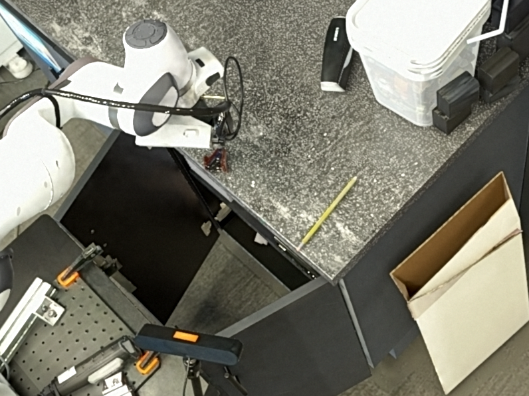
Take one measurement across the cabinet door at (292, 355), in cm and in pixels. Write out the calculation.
True size: about 30.7 cm
Endpoints: (225, 393), (352, 322)
Apparent size = sqrt((352 - 225)^2 + (393 - 322)^2) = 145 px
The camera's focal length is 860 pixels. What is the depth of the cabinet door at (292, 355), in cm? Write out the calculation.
Depth = focal length * true size / apparent size = 860 * 30.7 / 145 = 182.1 cm
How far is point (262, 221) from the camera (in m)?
1.651
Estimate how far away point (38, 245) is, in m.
1.836
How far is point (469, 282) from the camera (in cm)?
186.9
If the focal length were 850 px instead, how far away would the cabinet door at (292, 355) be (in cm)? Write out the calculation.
Depth = focal length * true size / apparent size = 850 * 30.7 / 145 = 180.0 cm
